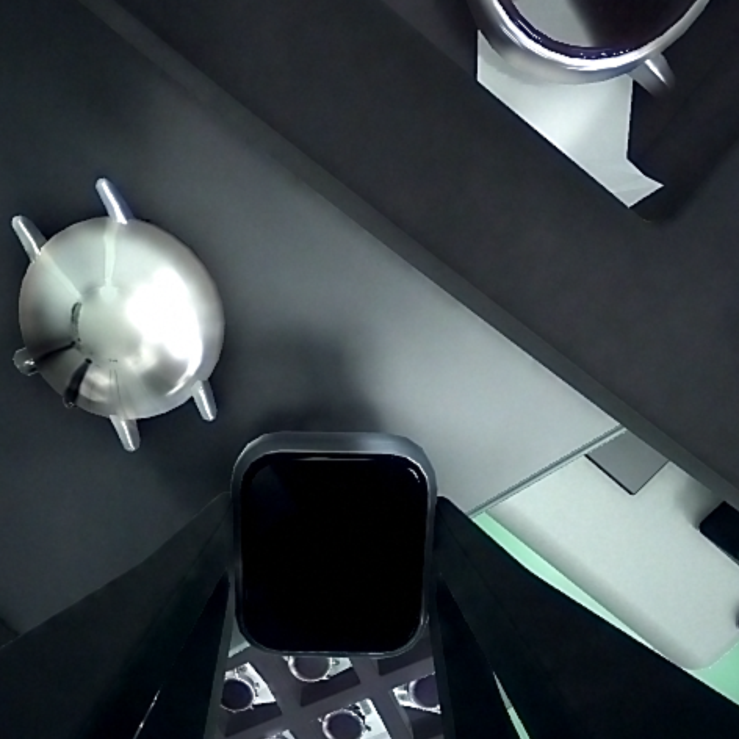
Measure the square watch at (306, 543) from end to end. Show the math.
Real size ≈ 3.6 cm
Edge pixels: (233, 542), (432, 546)
Apparent size = √((432 - 233)² + (546 - 542)²) = 199 px
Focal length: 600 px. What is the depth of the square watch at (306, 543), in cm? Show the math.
Depth = focal length · real size / apparent size = 600 · 3.6 / 199 = 10.9 cm
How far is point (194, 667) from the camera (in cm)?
9.7
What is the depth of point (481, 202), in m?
0.082
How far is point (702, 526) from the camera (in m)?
0.751
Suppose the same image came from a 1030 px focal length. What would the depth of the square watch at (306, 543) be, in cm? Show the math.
Depth = focal length · real size / apparent size = 1030 · 3.6 / 199 = 18.6 cm
